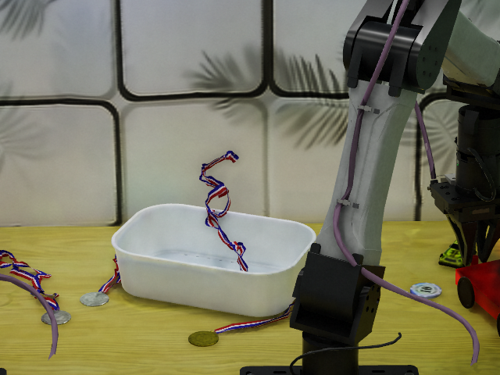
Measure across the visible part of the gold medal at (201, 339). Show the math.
Real size ~ 3.6 cm
Endpoints: (188, 339), (218, 339)
Size in pixels = 218 - 188 = 30 px
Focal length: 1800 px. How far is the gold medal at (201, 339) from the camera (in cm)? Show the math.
Distance = focal length * real size / size in pixels = 1800 * 3.6 / 30 = 216.0 cm
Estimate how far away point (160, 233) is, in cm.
236.2
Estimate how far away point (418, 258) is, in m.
2.353
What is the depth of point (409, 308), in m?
2.226
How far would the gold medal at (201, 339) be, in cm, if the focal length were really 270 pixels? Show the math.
Distance = focal length * real size / size in pixels = 270 * 3.6 / 30 = 32.4 cm
